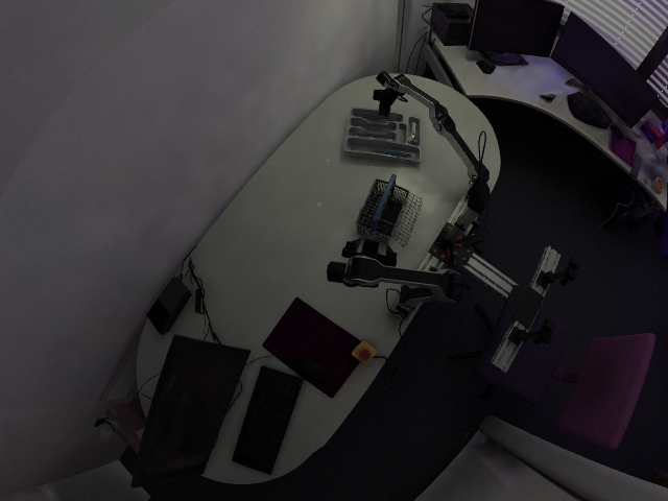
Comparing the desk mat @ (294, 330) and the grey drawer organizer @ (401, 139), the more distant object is the grey drawer organizer.
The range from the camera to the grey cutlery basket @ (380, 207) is 101.9 cm.
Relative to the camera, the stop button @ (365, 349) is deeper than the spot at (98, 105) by 45.8 cm.
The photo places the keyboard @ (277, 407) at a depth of 103.3 cm.
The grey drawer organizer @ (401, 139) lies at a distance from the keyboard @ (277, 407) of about 131.9 cm.
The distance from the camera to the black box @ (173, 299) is 116.4 cm.
